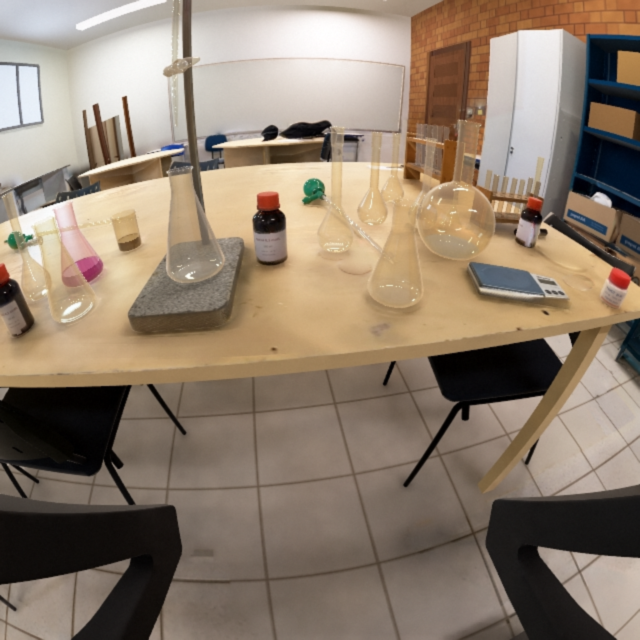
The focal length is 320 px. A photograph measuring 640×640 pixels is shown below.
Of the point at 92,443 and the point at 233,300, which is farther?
the point at 92,443

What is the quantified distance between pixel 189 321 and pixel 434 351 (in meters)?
0.25

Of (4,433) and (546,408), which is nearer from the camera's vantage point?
(4,433)

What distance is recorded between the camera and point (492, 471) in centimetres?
80.8

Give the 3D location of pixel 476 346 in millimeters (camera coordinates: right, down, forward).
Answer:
(170, 29, 315)

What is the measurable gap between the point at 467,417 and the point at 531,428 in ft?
0.62

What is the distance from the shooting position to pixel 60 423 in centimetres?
54.5

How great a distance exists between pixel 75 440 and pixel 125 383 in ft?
1.54

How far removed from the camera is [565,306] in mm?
347

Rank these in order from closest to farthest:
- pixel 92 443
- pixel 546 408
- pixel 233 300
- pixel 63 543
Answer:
1. pixel 63 543
2. pixel 233 300
3. pixel 92 443
4. pixel 546 408

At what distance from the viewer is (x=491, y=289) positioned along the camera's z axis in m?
0.36

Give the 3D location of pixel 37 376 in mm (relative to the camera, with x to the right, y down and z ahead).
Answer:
(-311, 62, 248)

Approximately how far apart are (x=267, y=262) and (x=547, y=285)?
1.334 feet

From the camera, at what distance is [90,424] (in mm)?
558

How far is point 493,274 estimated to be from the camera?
1.281ft

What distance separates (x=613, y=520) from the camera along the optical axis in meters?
0.03

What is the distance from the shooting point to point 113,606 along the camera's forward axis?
3.3cm
